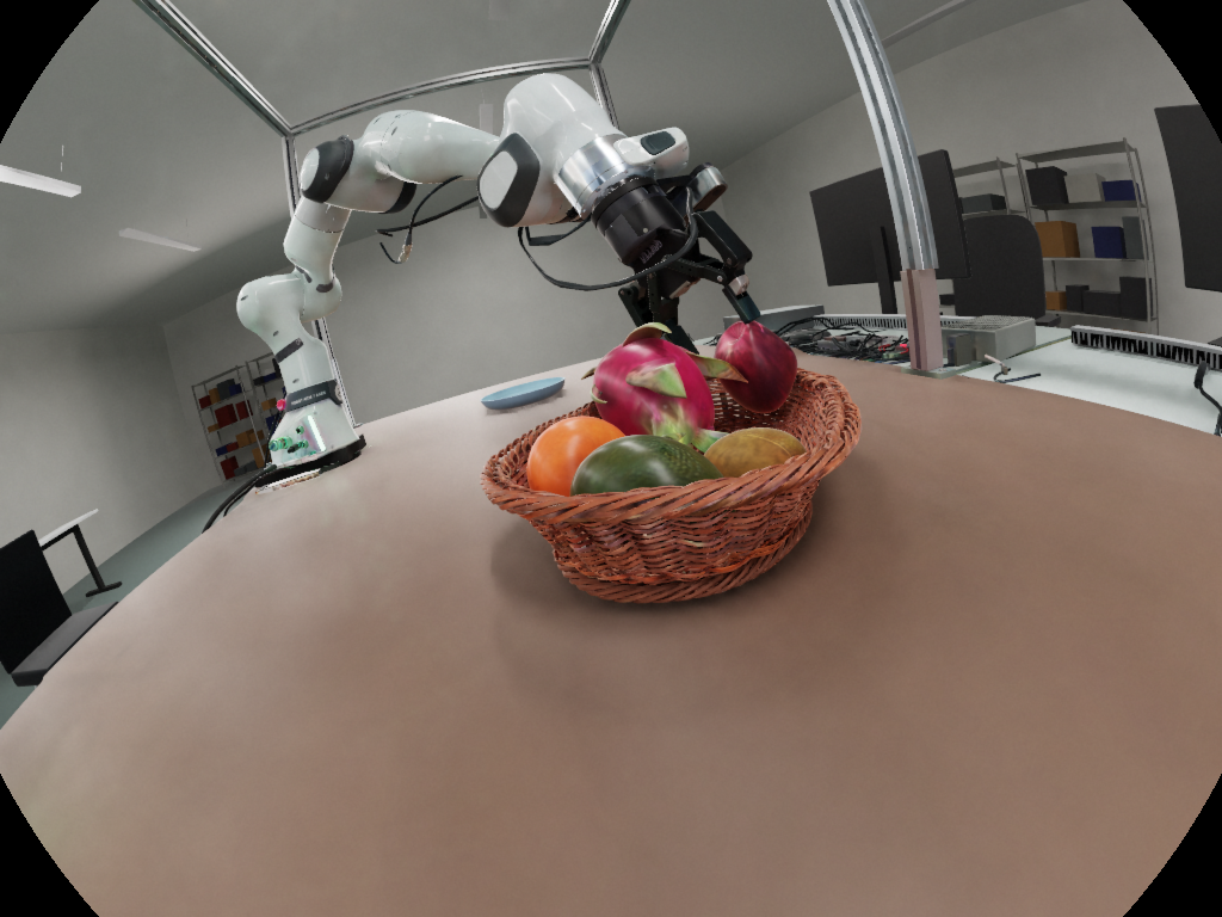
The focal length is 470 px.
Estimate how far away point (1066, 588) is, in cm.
15.0
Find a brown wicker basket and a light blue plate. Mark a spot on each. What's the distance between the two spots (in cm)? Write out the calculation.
Brown wicker basket: at (718, 557), depth ~ 22.6 cm
Light blue plate: at (525, 394), depth ~ 95.6 cm
Difference in the image plane ~ 29.1 cm
Depth difference = 95.6 - 22.6 = 73.0 cm
Total distance = sqrt(difference in the image plane**2 + depth difference**2) = sqrt(29.1**2 + 73.0**2) = 78.6 cm
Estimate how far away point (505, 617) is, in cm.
26.2
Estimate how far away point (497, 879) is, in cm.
10.8
